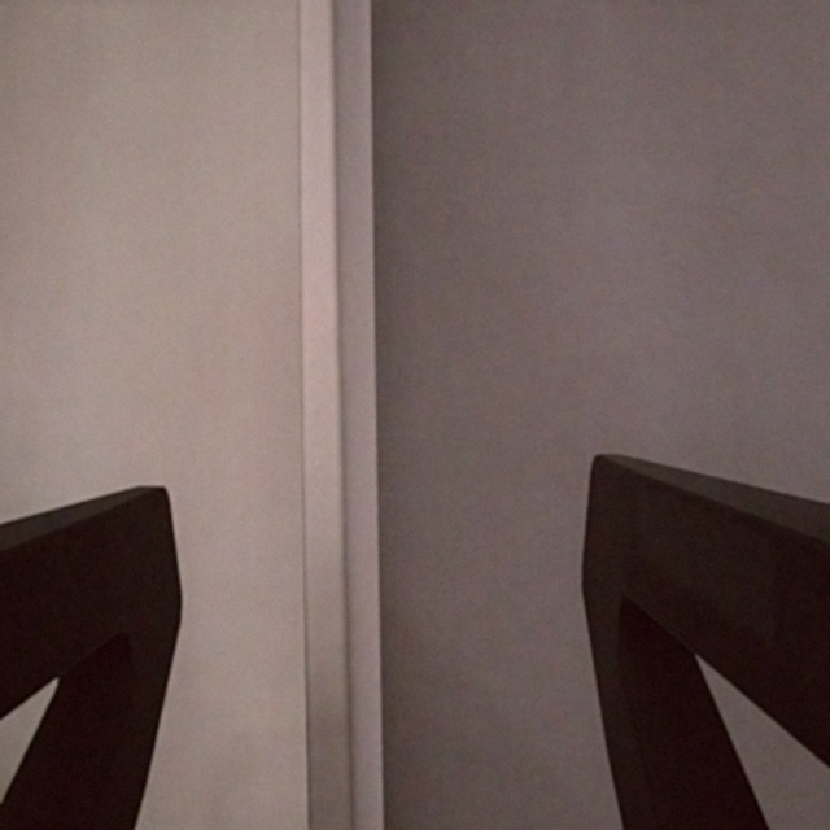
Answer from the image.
[request] In the wrist camera image, what side-to-side and up-down translation aligns the tool tip with the spot at pixel (444,30)?
1: right: 9 mm, up: 42 mm 2: right: 9 mm, down: 42 mm
[reply] 1: right: 9 mm, up: 42 mm
[request] Under 30 mm from my fingertips to the spot at pixel (480,418)?
1: Yes 2: No
[reply] 2: No
[request] What is the depth value of the spot at pixel (444,30)?
1: 170 mm 2: 85 mm
[reply] 1: 170 mm
[request] Alignment to the spot at pixel (88,44), two components please: lateral and vertical.
1: right: 59 mm, up: 40 mm 2: left: 59 mm, up: 40 mm 3: left: 59 mm, down: 40 mm 4: right: 59 mm, down: 40 mm
[reply] 2: left: 59 mm, up: 40 mm
